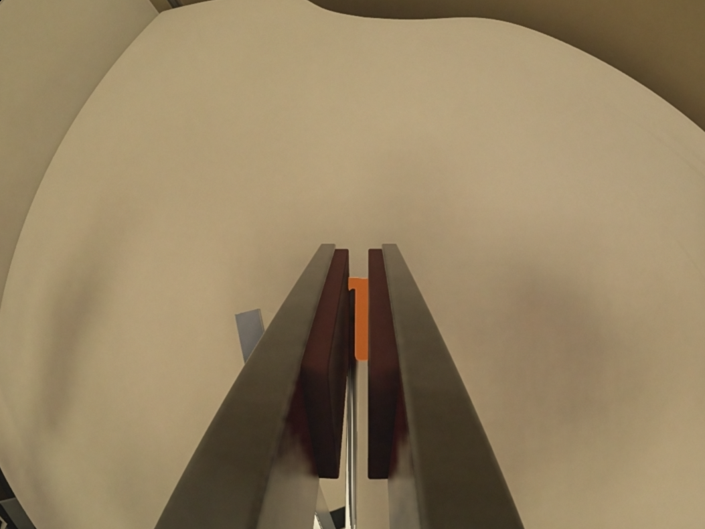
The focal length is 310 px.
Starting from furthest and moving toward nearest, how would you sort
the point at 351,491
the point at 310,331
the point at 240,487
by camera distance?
the point at 351,491, the point at 310,331, the point at 240,487

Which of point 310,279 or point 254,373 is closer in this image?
point 254,373

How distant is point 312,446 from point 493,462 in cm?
2.5

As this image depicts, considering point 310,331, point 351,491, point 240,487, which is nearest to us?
point 240,487

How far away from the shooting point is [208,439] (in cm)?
2.0

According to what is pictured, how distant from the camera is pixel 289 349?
0.106 ft

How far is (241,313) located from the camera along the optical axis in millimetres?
70

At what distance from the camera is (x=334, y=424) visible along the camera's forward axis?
0.035m

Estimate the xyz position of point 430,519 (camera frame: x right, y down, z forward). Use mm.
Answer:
(5, 16, 14)

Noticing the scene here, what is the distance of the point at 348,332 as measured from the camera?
0.068m

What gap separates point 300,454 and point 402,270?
3.5cm

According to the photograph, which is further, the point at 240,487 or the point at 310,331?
the point at 310,331

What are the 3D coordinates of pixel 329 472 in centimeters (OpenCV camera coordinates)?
(-0.3, 3.0, 3.8)

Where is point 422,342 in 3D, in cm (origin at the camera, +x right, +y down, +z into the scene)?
(0.8, 0.9, 3.3)

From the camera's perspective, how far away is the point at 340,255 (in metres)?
0.064

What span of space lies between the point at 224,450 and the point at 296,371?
0.012 m

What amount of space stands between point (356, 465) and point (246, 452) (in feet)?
0.169

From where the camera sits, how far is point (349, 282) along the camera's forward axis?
0.221 ft

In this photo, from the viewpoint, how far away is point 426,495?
0.016 metres

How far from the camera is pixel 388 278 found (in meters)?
0.051

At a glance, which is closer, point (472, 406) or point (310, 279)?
point (472, 406)

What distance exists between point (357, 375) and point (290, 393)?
40 mm
